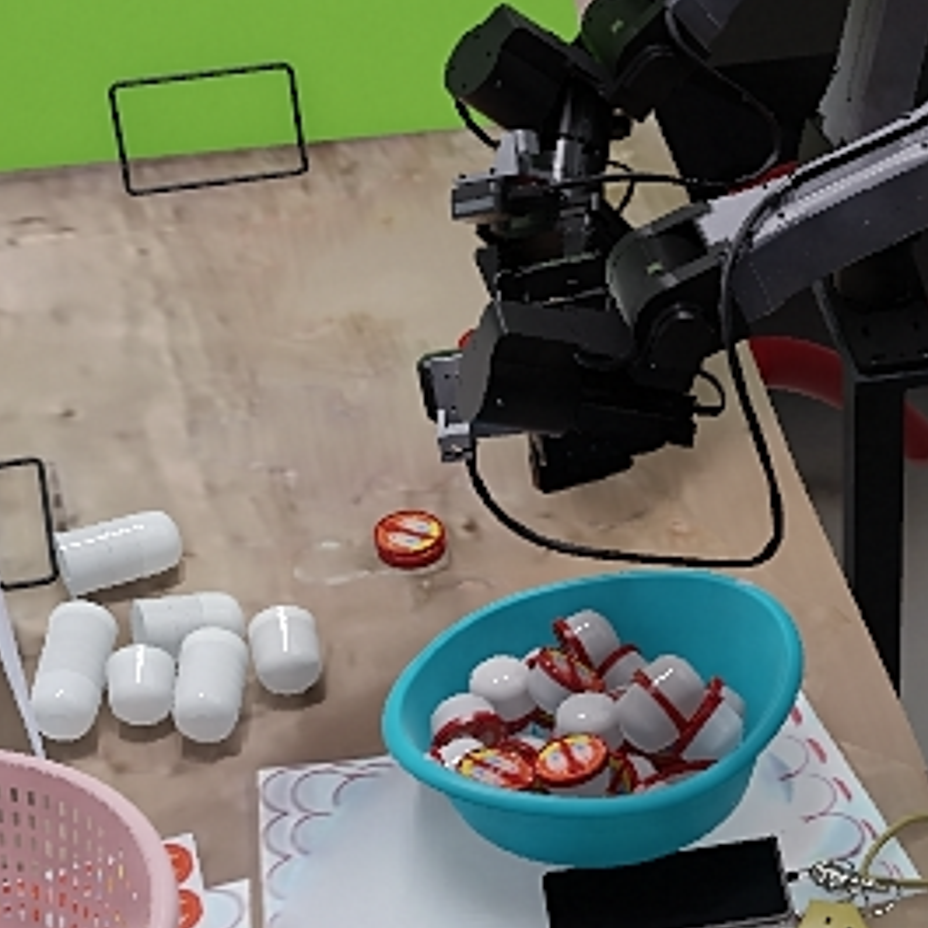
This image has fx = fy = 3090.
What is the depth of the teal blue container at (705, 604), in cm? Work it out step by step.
Physical span: about 25.5 cm
Edge pixels: (381, 719), (787, 719)
Span in pixels = 787 - 381 = 406 px
Depth = focal length * physical span / span in pixels = 3090 * 25.5 / 406 = 194.1 cm
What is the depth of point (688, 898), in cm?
194.7
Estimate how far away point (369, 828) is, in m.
2.00
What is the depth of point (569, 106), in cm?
218.9
